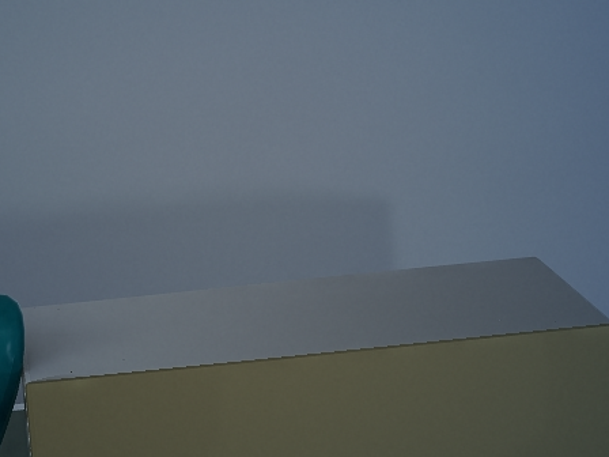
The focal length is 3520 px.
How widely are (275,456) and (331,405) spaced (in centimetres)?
4.8

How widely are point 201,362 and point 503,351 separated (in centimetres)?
19.2

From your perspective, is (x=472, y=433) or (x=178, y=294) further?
(x=178, y=294)

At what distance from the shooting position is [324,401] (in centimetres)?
223.5

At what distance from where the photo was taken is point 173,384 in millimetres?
2223

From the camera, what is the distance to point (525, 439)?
225.2 centimetres

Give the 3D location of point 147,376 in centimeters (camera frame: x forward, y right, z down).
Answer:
(222.1, -9.9, 9.3)

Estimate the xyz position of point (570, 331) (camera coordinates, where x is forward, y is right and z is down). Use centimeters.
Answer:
(224.6, 17.0, 6.6)

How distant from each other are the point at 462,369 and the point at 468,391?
15 millimetres

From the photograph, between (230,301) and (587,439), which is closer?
(587,439)

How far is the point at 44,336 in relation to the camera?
239.0cm

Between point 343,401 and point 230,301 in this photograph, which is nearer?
point 343,401

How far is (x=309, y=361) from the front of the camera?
2230 millimetres

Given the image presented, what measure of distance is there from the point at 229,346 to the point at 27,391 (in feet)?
0.485

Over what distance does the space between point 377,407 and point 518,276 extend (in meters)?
0.261

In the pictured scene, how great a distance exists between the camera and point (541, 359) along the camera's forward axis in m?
2.246

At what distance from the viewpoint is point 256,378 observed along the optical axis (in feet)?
7.310

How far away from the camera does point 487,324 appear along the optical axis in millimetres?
2286

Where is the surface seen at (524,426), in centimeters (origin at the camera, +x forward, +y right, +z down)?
(225.0, 14.0, 12.7)

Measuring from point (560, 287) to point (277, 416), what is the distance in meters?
0.269

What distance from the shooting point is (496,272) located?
249.0 cm
